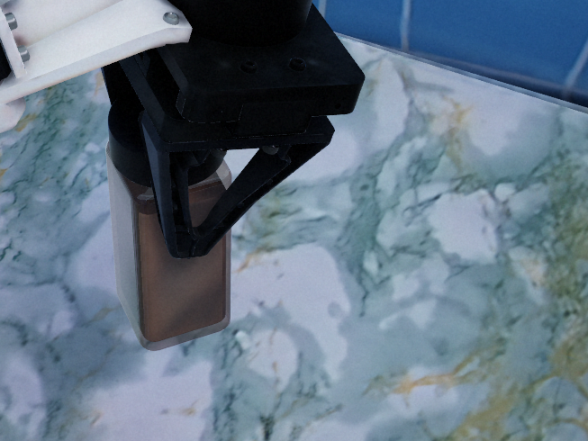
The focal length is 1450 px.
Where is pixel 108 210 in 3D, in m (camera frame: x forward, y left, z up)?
(0.757, 0.097, 0.005)

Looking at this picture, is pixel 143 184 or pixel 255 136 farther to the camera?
pixel 143 184

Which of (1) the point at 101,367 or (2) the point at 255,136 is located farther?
(1) the point at 101,367

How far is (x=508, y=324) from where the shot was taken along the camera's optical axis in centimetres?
72.0

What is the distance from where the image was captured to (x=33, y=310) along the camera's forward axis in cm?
70.6

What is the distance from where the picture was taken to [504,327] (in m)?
0.718

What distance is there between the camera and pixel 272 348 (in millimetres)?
699

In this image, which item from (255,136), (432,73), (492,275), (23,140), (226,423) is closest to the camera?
(255,136)

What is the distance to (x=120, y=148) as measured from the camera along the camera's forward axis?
0.518 metres

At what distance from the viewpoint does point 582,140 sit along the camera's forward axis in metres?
0.818

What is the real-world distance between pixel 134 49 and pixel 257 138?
0.176ft

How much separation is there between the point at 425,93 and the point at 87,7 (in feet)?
1.286

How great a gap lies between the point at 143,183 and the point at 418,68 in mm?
362

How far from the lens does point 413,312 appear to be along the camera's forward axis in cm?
72.1

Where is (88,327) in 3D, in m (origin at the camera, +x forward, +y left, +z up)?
(0.701, 0.100, -0.052)

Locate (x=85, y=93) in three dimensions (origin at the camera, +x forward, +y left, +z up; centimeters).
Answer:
(81.9, 11.8, 7.2)

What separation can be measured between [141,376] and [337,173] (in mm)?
173

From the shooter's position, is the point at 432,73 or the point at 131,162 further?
the point at 432,73

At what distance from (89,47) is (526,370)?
1.051 ft

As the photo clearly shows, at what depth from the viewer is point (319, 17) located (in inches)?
20.00

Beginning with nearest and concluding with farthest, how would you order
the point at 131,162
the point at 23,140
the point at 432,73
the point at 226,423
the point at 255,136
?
the point at 255,136 < the point at 131,162 < the point at 226,423 < the point at 23,140 < the point at 432,73

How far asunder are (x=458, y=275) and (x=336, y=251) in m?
0.064

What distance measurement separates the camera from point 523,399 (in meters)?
0.688
